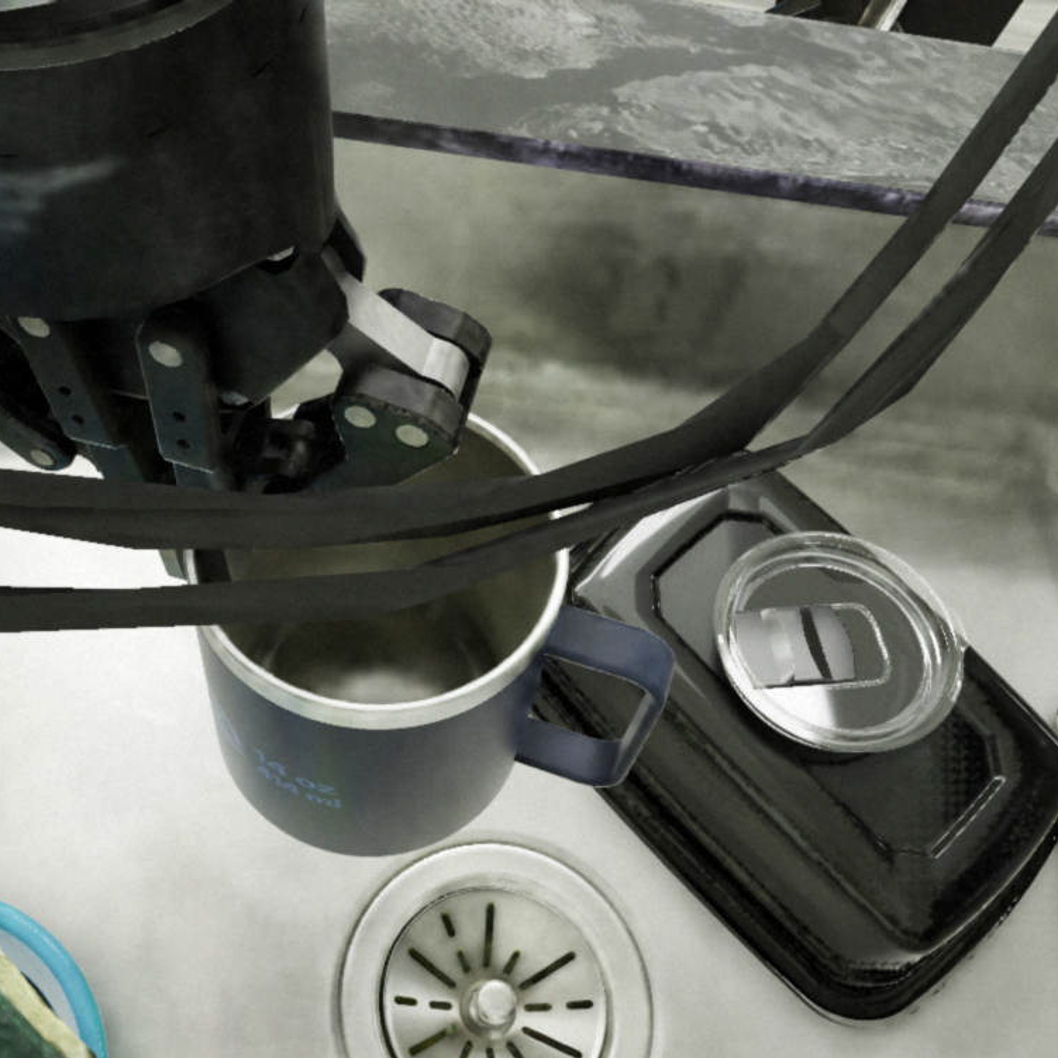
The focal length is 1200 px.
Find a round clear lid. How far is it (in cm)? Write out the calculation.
Pixel: (831, 652)
Opposite edges: (720, 584), (954, 702)
Apparent span = sqrt((954 - 720)^2 + (702 - 584)^2) = 262 px
Actual span: about 8.9 cm
Distance = focal length * actual span / apparent span = 1200 * 8.9 / 262 = 40.8 cm
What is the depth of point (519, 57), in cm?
44.5
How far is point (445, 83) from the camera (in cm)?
43.4
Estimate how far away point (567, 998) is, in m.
0.45
